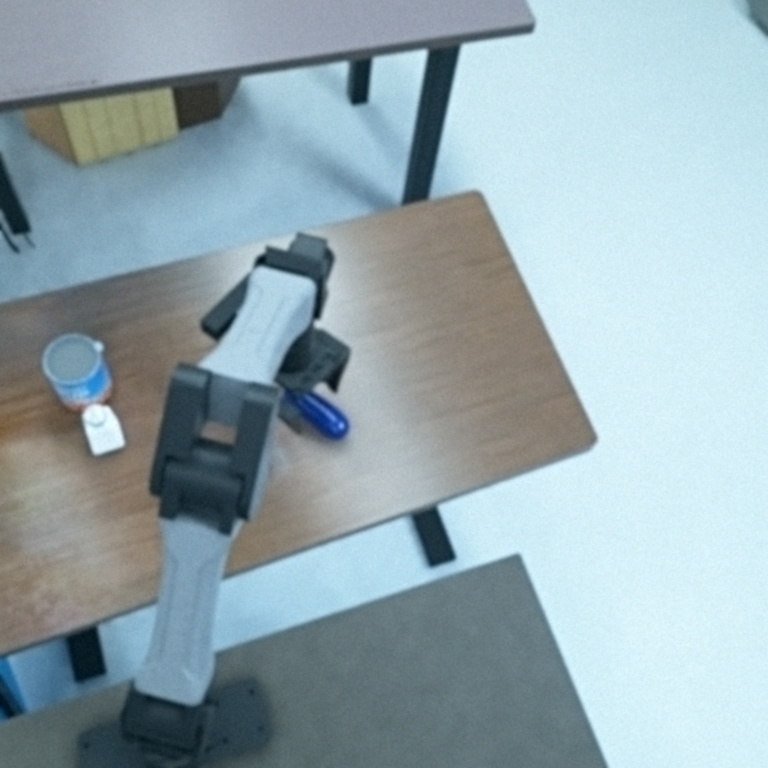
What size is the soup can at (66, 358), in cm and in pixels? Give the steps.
Physical span: about 6.9 cm
Endpoints: (45, 354), (99, 365)
Span in pixels = sqrt((99 - 45)^2 + (365 - 354)^2) = 55 px
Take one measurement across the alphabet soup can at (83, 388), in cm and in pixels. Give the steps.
Physical span: about 6.4 cm
Endpoints: (61, 398), (109, 378)
Span in pixels = sqrt((109 - 61)^2 + (398 - 378)^2) = 52 px
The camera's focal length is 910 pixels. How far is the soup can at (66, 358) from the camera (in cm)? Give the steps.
Distance = focal length * physical span / span in pixels = 910 * 6.9 / 55 = 114.2 cm
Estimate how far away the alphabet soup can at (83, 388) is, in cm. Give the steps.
Distance = focal length * physical span / span in pixels = 910 * 6.4 / 52 = 112.0 cm
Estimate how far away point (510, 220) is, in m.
2.296
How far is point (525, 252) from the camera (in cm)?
225.7
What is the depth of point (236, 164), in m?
2.296
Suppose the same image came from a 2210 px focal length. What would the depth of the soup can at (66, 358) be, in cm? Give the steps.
Distance = focal length * physical span / span in pixels = 2210 * 6.9 / 55 = 277.3 cm
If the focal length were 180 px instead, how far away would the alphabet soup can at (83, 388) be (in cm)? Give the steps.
Distance = focal length * physical span / span in pixels = 180 * 6.4 / 52 = 22.2 cm
